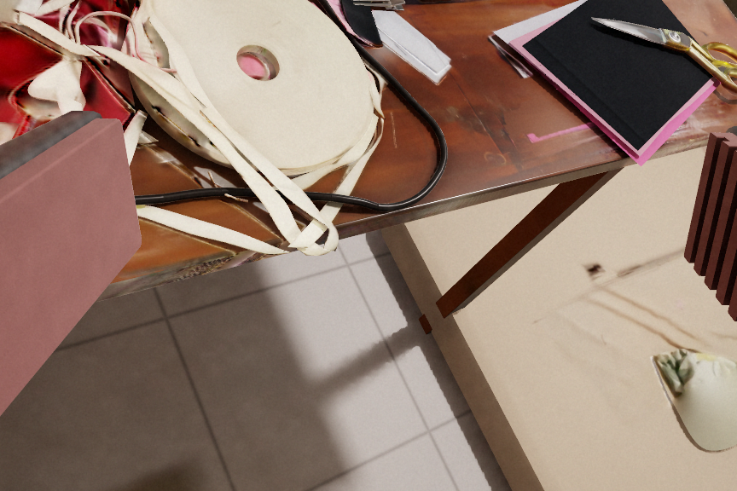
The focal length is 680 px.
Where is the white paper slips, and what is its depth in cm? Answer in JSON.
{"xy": [406, 39], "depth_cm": 58.9}
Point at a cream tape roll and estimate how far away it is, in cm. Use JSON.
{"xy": [319, 60], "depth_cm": 51.5}
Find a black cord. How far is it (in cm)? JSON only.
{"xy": [441, 164], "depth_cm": 53.0}
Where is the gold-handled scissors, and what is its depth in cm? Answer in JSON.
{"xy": [688, 47], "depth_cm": 76.3}
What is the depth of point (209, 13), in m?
0.483
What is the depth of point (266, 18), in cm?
50.8
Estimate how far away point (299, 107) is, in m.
0.486
